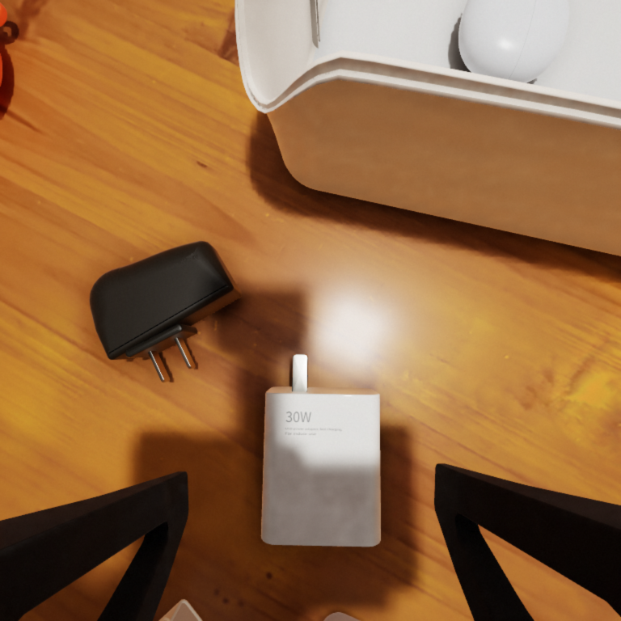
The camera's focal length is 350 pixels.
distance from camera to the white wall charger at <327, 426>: 13.5 cm
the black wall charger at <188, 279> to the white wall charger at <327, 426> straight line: 8.3 cm
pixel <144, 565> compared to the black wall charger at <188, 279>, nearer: pixel <144, 565>
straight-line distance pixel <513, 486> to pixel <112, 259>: 18.2 cm
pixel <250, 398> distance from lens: 16.3 cm
